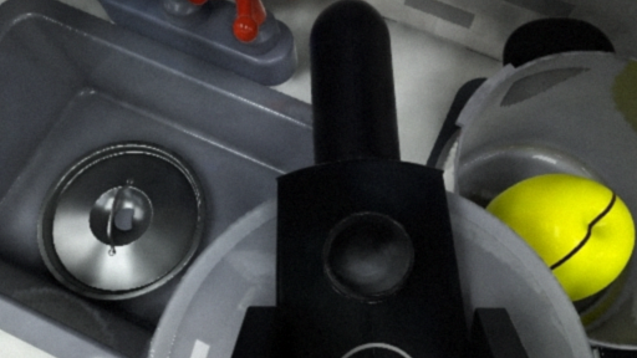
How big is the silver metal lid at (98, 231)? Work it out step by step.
Real size ≈ 11.9 cm
Edges: (43, 259), (200, 181)
Apparent size = √((200 − 43)² + (259 − 181)²) = 175 px
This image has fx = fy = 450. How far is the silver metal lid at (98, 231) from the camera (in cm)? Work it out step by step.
Distance = focal length × real size / apparent size = 450 × 11.9 / 175 = 30.6 cm
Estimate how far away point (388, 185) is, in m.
0.13
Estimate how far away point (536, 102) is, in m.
0.22
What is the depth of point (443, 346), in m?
0.11
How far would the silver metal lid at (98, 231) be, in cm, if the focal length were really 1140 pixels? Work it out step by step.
Distance = focal length × real size / apparent size = 1140 × 11.9 / 175 = 77.5 cm
